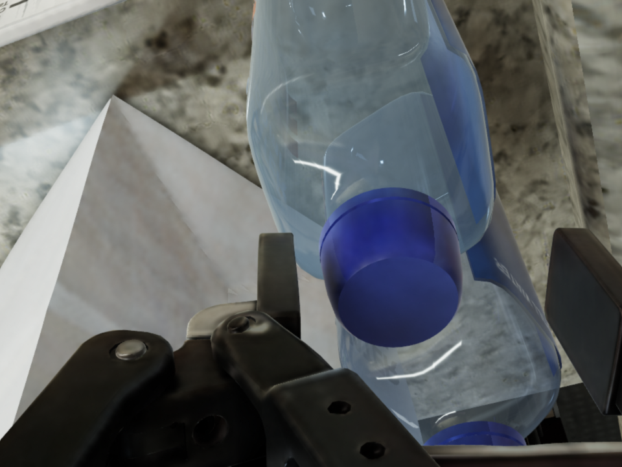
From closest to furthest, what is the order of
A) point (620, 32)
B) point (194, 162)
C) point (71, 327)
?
point (620, 32) < point (71, 327) < point (194, 162)

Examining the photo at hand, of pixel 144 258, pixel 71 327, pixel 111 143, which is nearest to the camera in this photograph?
pixel 71 327

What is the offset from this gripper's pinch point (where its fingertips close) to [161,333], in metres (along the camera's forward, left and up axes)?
(0.088, 0.073, -0.026)

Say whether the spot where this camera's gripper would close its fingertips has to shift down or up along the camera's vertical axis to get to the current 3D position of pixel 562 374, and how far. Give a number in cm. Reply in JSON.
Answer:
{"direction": "down", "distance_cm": 7.2}

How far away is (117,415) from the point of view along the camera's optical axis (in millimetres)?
105

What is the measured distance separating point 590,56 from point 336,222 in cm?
8.6

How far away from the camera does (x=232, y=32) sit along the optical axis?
32.1cm

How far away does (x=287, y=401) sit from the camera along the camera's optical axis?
0.097 metres

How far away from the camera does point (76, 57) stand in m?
0.326

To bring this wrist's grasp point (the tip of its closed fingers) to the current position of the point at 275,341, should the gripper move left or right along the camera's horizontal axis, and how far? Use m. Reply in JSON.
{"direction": "left", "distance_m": 0.029}

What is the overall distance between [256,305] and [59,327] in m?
0.111

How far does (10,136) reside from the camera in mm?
348

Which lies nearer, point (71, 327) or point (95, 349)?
point (95, 349)

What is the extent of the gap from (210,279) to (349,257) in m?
0.159

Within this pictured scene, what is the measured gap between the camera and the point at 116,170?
0.997 feet

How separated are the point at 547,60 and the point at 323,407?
26.0 cm

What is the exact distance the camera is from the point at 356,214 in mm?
170

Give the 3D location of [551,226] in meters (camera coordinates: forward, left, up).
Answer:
(0.385, -0.116, 0.003)

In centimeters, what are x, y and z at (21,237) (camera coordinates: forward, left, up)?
(36.9, 13.5, -0.2)

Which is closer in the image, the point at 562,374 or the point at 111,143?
the point at 111,143

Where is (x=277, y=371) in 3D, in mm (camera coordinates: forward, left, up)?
(109, 5, -19)

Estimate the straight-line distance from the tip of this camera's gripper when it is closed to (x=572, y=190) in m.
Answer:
0.210

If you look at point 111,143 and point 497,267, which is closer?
point 497,267

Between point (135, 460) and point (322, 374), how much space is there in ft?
0.120

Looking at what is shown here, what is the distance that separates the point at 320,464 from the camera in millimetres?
87

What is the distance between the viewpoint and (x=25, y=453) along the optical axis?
0.094 metres
